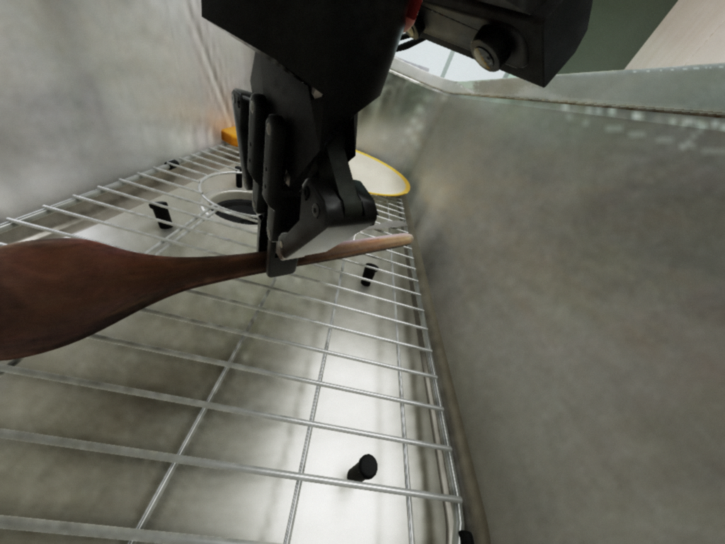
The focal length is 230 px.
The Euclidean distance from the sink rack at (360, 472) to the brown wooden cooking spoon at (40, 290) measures 18.7 cm.
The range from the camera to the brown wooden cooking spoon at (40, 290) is 11.3 cm.
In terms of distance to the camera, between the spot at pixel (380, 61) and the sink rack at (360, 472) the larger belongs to the sink rack at (360, 472).
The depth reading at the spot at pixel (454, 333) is 22.7 cm.
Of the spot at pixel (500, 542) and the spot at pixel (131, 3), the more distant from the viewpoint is the spot at pixel (131, 3).
